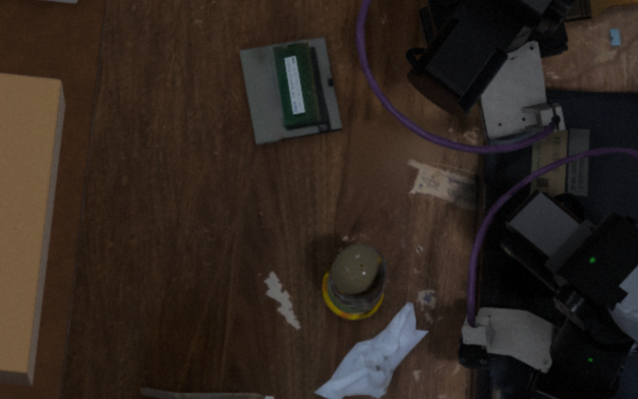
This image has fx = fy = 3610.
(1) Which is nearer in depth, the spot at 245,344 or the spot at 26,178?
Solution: spot at 26,178
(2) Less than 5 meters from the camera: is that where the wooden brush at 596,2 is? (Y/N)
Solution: Y
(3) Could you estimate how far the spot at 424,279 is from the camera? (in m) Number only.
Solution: 3.03
